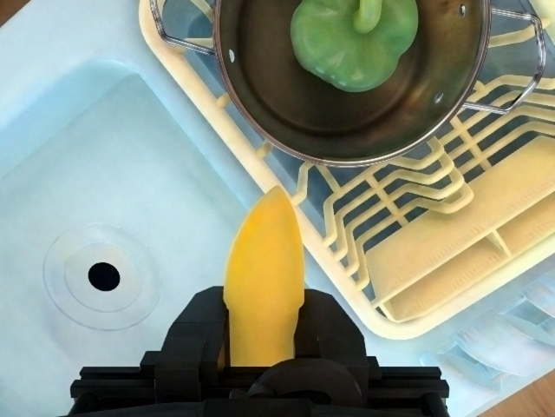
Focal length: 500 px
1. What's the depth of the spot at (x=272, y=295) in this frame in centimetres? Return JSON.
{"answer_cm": 15.5}
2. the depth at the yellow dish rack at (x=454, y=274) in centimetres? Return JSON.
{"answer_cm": 22.6}
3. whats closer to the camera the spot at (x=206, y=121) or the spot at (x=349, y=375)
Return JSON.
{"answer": "spot at (x=349, y=375)"}
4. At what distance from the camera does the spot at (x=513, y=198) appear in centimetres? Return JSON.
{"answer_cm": 21.7}
